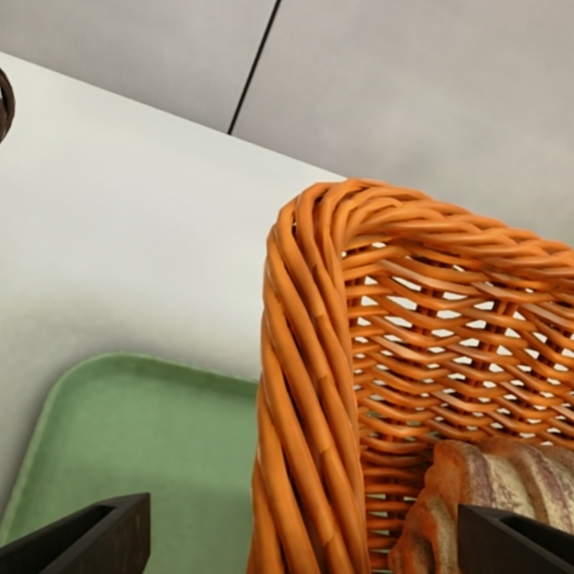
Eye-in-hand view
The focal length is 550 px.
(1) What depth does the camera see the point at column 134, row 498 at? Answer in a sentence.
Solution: The z-distance from the camera to the point at column 134, row 498 is 3.4 in.
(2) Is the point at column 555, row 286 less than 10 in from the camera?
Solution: yes
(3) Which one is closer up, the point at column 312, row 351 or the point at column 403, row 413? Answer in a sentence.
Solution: Of the point at column 312, row 351 and the point at column 403, row 413, the lower depth value goes to the point at column 312, row 351.
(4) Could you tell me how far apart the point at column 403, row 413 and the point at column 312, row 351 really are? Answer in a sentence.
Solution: Measured point to point, the point at column 403, row 413 and the point at column 312, row 351 are 3.5 in apart.
